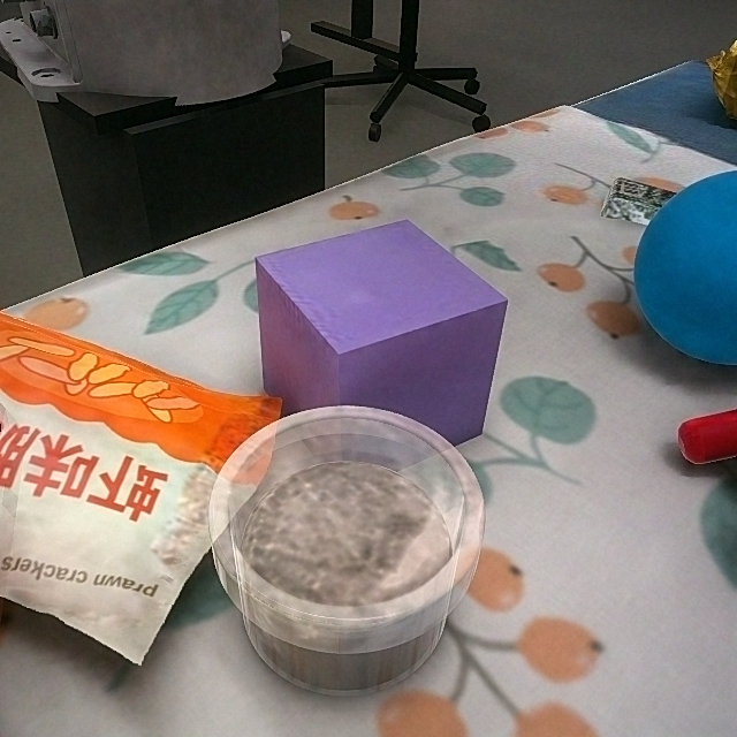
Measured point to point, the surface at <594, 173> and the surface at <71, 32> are 29.8 cm apart.
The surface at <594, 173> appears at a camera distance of 36.7 cm.
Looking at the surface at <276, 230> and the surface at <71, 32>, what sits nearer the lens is the surface at <276, 230>.
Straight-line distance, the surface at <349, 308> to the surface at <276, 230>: 14.1 cm.
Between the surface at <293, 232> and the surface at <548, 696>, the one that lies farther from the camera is the surface at <293, 232>.
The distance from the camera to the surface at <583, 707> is 15.3 cm.
